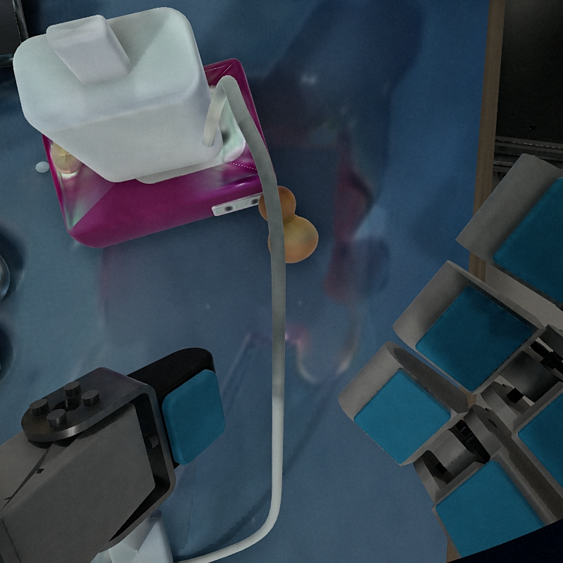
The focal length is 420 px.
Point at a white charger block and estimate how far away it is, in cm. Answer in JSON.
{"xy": [115, 70], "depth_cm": 12.0}
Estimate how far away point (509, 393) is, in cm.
11.7
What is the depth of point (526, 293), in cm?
97.1
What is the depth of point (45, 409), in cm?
9.5
